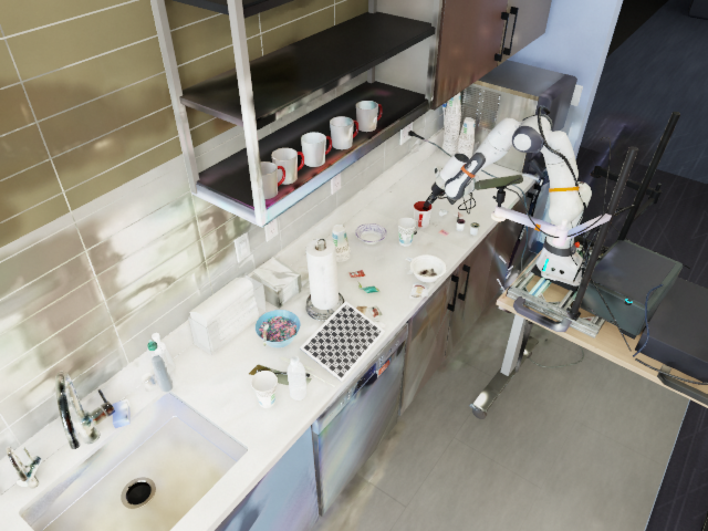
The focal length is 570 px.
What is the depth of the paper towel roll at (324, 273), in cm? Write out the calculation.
True span ≈ 11.2 cm
Endpoints: (308, 275), (337, 272)
Apparent span = √((337 − 308)² + (275 − 272)²) = 29 px
Distance = focal length × true span / apparent span = 570 × 11.2 / 29 = 220.1 cm
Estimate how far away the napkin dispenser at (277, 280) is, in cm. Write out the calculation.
True span ≈ 18.5 cm
Endpoints: (264, 263), (291, 298)
Apparent span = √((291 − 264)² + (298 − 263)²) = 44 px
Distance = focal length × true span / apparent span = 570 × 18.5 / 44 = 239.7 cm
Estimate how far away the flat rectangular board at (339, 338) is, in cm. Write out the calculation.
True span ≈ 19.7 cm
Endpoints: (323, 324), (362, 357)
Apparent span = √((362 − 323)² + (357 − 324)²) = 51 px
Distance = focal length × true span / apparent span = 570 × 19.7 / 51 = 220.2 cm
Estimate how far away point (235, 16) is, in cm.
137.5
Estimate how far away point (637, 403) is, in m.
3.061
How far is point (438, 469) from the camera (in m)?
2.761
